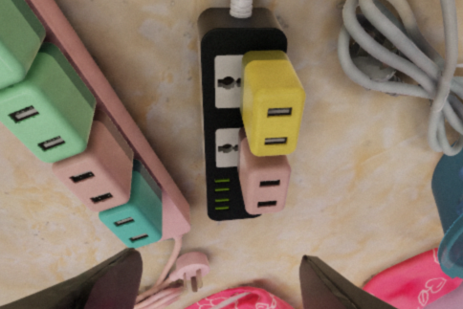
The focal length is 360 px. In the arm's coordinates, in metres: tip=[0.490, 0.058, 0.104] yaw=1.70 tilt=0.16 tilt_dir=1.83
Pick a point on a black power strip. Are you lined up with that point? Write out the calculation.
Black power strip: at (217, 86)
Spot straight below the gripper: (197, 70)
Offset right in the image ≈ 0.010 m
Offset up in the image ≈ 0.006 m (measured parallel to the ground, though from here the point appears below the landing spot)
Image right, in the arm's axes = (cos(yaw), sin(yaw)) = (cos(1.70), sin(1.70)) = (-0.129, 0.992)
Image up, in the arm's axes = (-sin(yaw), cos(yaw)) = (-0.992, -0.129)
Move = offset right * image right + offset up * image up = 0.010 * (-0.129, 0.992) + 0.006 * (-0.992, -0.129) = (-0.007, 0.009) m
Target = tip + move = (0.490, 0.058) + (-0.007, 0.009) = (0.483, 0.067) m
Length of the move = sqrt((-0.007)^2 + 0.009^2) = 0.011 m
Lined up (within 0.02 m)? 0.011 < 0.02, so yes
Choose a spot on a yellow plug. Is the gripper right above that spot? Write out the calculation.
Yellow plug: at (277, 89)
Spot straight below the gripper: (197, 70)
Offset right in the image ≈ 0.034 m
Offset up in the image ≈ 0.029 m (measured parallel to the ground, though from here the point appears below the landing spot)
Image right, in the arm's axes = (cos(yaw), sin(yaw)) = (cos(1.70), sin(1.70)) = (-0.129, 0.992)
Image up, in the arm's axes = (-sin(yaw), cos(yaw)) = (-0.992, -0.129)
Move = offset right * image right + offset up * image up = 0.034 * (-0.129, 0.992) + 0.029 * (-0.992, -0.129) = (-0.033, 0.030) m
Target = tip + move = (0.490, 0.058) + (-0.033, 0.030) = (0.457, 0.088) m
Length of the move = sqrt((-0.033)^2 + 0.030^2) = 0.045 m
Lined up (within 0.02 m)? 0.045 >= 0.02, so no
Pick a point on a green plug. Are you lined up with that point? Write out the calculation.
Green plug: at (57, 109)
Spot straight below the gripper: (197, 70)
Offset right in the image ≈ -0.069 m
Offset up in the image ≈ 0.020 m (measured parallel to the ground, though from here the point appears below the landing spot)
Image right, in the arm's axes = (cos(yaw), sin(yaw)) = (cos(1.70), sin(1.70)) = (-0.129, 0.992)
Image up, in the arm's axes = (-sin(yaw), cos(yaw)) = (-0.992, -0.129)
Move = offset right * image right + offset up * image up = -0.069 * (-0.129, 0.992) + 0.020 * (-0.992, -0.129) = (-0.011, -0.071) m
Target = tip + move = (0.490, 0.058) + (-0.011, -0.071) = (0.479, -0.013) m
Length of the move = sqrt((-0.011)^2 + (-0.071)^2) = 0.072 m
Lined up (within 0.02 m)? 0.072 >= 0.02, so no
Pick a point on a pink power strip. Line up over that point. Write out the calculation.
Pink power strip: at (175, 225)
Spot straight below the gripper: (197, 70)
Offset right in the image ≈ -0.027 m
Offset up in the image ≈ -0.123 m
Image right, in the arm's axes = (cos(yaw), sin(yaw)) = (cos(1.70), sin(1.70)) = (-0.129, 0.992)
Image up, in the arm's axes = (-sin(yaw), cos(yaw)) = (-0.992, -0.129)
Move = offset right * image right + offset up * image up = -0.027 * (-0.129, 0.992) + (-0.123) * (-0.992, -0.129) = (0.125, -0.011) m
Target = tip + move = (0.490, 0.058) + (0.125, -0.011) = (0.615, 0.047) m
Length of the move = sqrt(0.125^2 + (-0.011)^2) = 0.125 m
Lined up before moving (within 0.02 m)? 0.125 >= 0.02, so no
